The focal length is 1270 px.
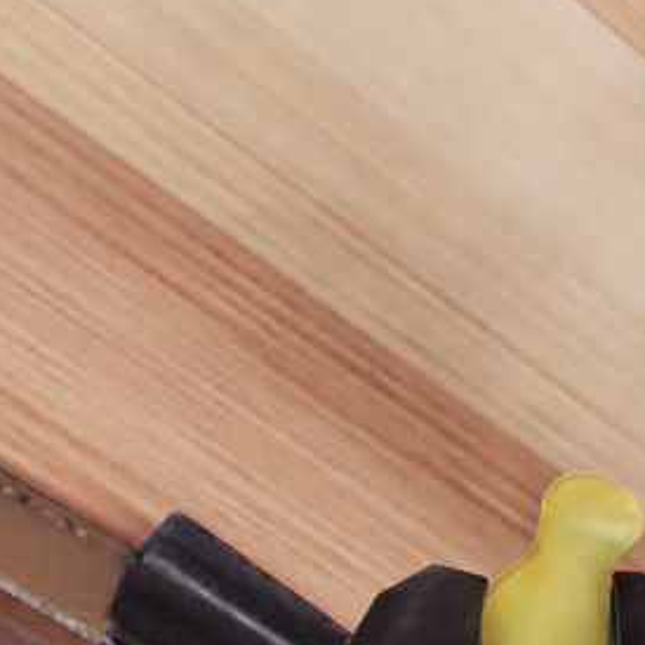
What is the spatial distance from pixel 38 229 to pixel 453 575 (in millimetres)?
98

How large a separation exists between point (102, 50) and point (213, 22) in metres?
0.017

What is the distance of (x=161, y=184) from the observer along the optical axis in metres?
0.200

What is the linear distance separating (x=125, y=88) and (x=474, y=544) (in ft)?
0.300

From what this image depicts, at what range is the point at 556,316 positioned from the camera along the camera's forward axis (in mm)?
197

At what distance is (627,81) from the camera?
0.600ft

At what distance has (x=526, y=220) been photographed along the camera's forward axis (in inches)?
7.58

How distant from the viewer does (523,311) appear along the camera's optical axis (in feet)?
0.648

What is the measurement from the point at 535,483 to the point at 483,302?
33 millimetres

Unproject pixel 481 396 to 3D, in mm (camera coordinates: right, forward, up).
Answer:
(26, 204, -12)

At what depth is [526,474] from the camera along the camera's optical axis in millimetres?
208

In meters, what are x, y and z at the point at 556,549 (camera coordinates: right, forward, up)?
(0.025, 0.132, -0.024)

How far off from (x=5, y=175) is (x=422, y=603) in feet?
0.343

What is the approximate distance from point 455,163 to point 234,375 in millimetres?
50

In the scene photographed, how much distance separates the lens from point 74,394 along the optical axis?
215 millimetres

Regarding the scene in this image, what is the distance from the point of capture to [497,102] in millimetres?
187

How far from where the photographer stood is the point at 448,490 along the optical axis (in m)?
0.211

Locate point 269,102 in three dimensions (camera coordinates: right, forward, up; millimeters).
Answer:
(-7, 192, 32)
